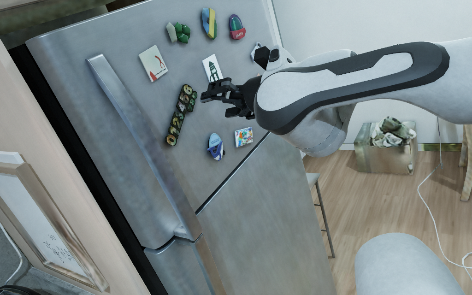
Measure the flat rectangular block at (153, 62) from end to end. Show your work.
True size ≈ 6.2 cm
Edge pixels: (147, 49), (160, 76)
Size in pixels = √((160 − 147)² + (76 − 49)²) = 30 px
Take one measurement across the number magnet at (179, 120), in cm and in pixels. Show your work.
True size ≈ 15.5 cm
Edge pixels: (171, 146), (191, 87)
Size in pixels = √((191 − 171)² + (146 − 87)²) = 62 px
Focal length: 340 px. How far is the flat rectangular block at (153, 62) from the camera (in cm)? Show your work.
Distance = focal length × true size / size in pixels = 340 × 6.2 / 30 = 70.3 cm
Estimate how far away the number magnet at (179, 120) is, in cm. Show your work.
Distance = focal length × true size / size in pixels = 340 × 15.5 / 62 = 85.0 cm
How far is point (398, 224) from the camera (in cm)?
217.9
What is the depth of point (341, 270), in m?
2.003
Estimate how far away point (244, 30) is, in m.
1.000
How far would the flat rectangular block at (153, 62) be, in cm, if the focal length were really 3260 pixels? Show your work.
Distance = focal length × true size / size in pixels = 3260 × 6.2 / 30 = 673.7 cm
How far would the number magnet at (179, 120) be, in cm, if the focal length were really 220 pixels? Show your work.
Distance = focal length × true size / size in pixels = 220 × 15.5 / 62 = 55.0 cm
